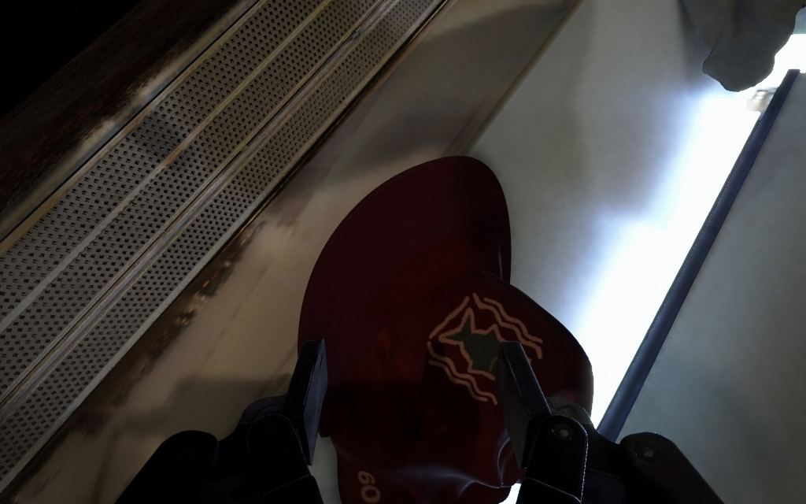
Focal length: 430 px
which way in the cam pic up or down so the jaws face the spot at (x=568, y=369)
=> Down.
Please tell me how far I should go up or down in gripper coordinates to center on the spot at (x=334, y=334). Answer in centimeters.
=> 2.7 centimeters down.
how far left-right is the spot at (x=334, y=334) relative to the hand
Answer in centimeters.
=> 3.9 centimeters to the left.
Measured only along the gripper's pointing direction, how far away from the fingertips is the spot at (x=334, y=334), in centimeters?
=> Around 5.0 centimeters.
